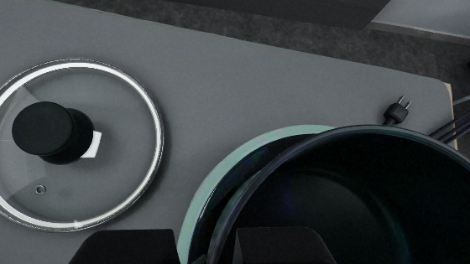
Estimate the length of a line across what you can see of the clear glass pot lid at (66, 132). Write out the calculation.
Actual size ≈ 19.6 cm
Endpoints: (66, 57), (66, 232)
Apparent size = 232 - 57 = 175 px
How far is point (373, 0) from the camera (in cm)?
108.3
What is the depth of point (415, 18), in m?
1.209
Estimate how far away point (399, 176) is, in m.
0.168
